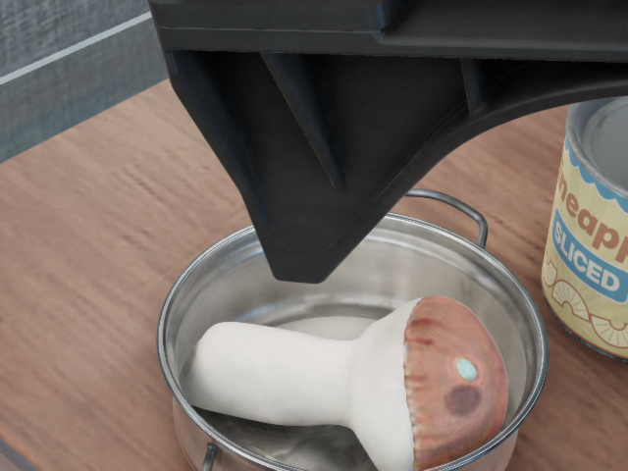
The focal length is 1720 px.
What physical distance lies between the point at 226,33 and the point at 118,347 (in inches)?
6.42

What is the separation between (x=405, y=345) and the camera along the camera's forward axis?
1.324 ft

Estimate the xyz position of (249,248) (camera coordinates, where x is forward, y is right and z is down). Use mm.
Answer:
(464, -17, 4)

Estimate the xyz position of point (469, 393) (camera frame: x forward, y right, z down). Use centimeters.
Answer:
(40.7, 3.7, 3.7)

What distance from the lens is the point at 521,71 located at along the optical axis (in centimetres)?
32.7

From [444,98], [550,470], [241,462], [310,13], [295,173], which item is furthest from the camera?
[550,470]

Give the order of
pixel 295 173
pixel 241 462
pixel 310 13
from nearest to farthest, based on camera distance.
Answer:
pixel 310 13 → pixel 295 173 → pixel 241 462

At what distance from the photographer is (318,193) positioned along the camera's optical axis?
14.54 inches

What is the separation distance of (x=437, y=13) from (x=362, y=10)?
0.050 ft

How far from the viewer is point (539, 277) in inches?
19.68

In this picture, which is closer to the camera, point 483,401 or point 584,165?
point 483,401

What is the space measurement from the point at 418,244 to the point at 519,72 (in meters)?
0.145

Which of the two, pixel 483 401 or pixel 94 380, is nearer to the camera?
pixel 483 401

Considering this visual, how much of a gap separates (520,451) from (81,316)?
0.127 m

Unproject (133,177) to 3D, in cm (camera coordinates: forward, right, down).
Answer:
(52.7, -5.5, -1.8)

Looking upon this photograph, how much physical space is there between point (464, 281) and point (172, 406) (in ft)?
0.280

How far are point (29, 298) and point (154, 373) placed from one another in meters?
0.046

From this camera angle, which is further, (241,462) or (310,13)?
(241,462)

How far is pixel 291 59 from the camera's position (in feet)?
1.103

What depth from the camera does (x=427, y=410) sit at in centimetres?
40.0

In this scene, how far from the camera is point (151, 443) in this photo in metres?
0.445

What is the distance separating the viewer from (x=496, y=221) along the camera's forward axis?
51.8 cm

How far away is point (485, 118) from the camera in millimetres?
322
